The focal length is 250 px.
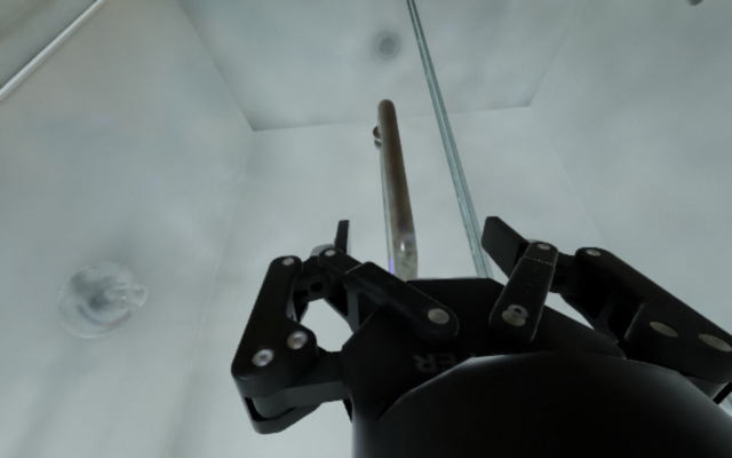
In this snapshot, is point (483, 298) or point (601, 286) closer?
point (483, 298)

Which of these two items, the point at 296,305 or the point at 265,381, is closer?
the point at 265,381

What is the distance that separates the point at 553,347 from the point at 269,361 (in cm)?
7.9

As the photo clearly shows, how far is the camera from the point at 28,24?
0.506m

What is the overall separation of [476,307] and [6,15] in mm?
932

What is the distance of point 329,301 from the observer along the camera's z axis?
119mm

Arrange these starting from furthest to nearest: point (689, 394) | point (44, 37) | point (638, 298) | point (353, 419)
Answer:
1. point (44, 37)
2. point (638, 298)
3. point (353, 419)
4. point (689, 394)

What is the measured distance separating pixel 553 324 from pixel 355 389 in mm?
65

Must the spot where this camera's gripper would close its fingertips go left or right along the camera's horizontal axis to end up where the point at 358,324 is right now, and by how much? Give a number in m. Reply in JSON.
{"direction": "left", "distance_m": 0.036}

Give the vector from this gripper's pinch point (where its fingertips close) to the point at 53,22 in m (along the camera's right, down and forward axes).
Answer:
(-0.717, -0.448, 0.373)

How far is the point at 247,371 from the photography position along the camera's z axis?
0.065 m

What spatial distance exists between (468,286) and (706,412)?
6.2cm

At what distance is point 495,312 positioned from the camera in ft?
0.251

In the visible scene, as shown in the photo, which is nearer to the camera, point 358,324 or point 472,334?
point 472,334

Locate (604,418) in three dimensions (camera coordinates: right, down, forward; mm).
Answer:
(31, 24, 32)

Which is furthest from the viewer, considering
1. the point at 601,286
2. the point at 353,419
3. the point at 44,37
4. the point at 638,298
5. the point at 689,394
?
the point at 44,37

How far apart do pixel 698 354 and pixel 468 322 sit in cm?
5.8

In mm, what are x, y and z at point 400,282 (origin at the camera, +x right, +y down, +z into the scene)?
(12, 19, 89)

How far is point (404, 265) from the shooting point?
18.6 cm

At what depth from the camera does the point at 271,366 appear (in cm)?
6.6

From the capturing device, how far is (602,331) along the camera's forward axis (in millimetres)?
101

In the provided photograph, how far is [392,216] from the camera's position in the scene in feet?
0.649

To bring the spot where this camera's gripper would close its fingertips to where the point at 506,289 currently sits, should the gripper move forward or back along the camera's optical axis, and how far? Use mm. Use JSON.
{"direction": "back", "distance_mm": 88}

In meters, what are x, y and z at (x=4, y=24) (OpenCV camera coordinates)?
(-0.686, -0.387, 0.474)

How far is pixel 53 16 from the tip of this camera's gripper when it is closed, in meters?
0.931

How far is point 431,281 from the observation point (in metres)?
0.100

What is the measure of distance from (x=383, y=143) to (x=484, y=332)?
19.7cm
